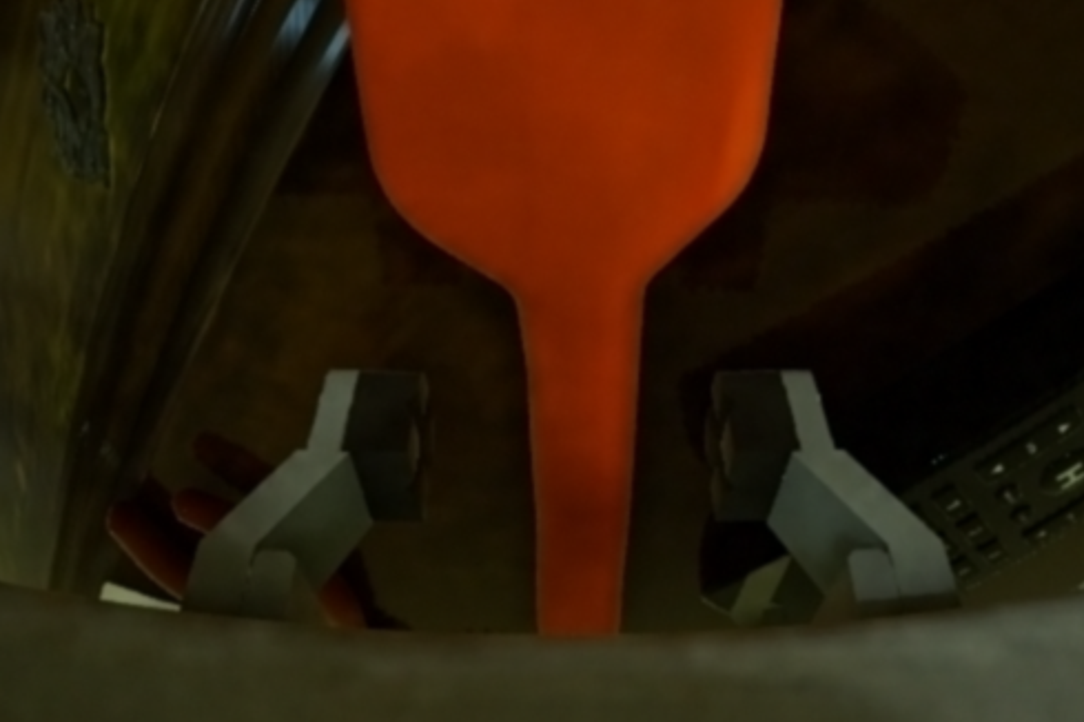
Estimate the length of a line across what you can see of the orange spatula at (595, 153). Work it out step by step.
Physical span ≈ 5.3 cm
Endpoints: (370, 153), (759, 153)
Apparent span = 759 − 370 = 389 px
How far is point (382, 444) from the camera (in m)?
0.106
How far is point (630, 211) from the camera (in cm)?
10.9
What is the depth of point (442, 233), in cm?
11.4
